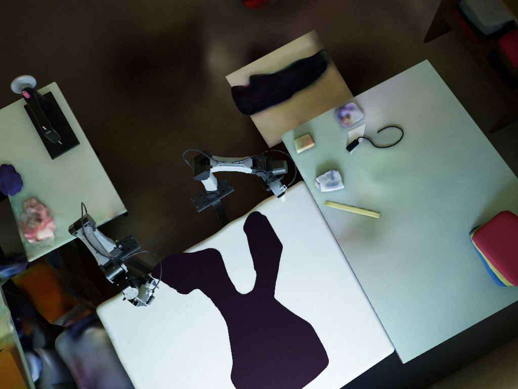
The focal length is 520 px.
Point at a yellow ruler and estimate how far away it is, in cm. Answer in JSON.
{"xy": [330, 203], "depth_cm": 256.1}
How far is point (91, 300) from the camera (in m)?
3.03
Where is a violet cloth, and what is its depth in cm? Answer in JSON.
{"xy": [8, 183], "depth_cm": 272.3}
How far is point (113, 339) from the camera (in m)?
2.42
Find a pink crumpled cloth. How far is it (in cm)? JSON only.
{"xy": [34, 213], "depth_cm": 266.2}
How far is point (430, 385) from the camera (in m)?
3.09
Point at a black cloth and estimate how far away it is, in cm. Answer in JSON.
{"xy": [306, 71], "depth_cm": 296.6}
